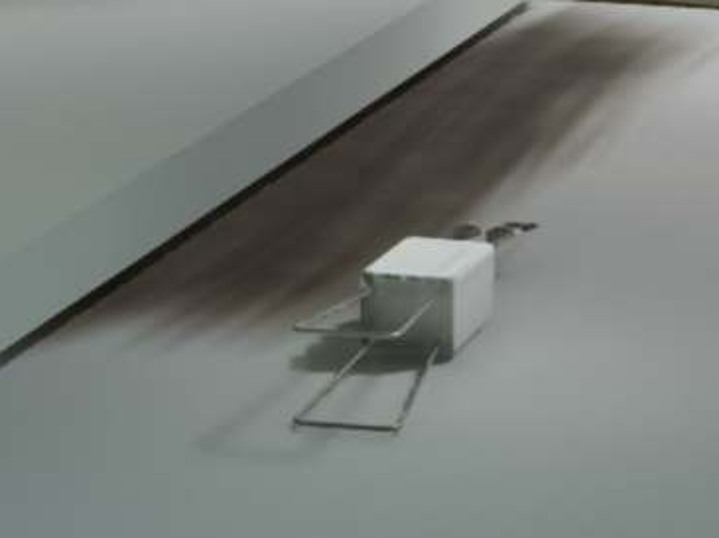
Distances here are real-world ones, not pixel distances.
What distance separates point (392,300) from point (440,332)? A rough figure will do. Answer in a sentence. The distance is about 1 cm.
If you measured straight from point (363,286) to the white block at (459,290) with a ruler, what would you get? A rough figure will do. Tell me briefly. Estimated: 2 cm.
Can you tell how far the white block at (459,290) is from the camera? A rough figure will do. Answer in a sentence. Its depth is about 69 cm.
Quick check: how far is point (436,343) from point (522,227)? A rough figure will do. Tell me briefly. Roughly 7 cm.
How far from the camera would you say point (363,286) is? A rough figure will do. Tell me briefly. Approximately 69 cm.
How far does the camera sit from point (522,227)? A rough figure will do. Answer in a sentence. I'd estimate 76 cm.
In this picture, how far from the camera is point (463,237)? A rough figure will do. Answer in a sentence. The camera is 75 cm from point (463,237).
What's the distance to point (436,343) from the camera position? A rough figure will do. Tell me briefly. About 69 cm.
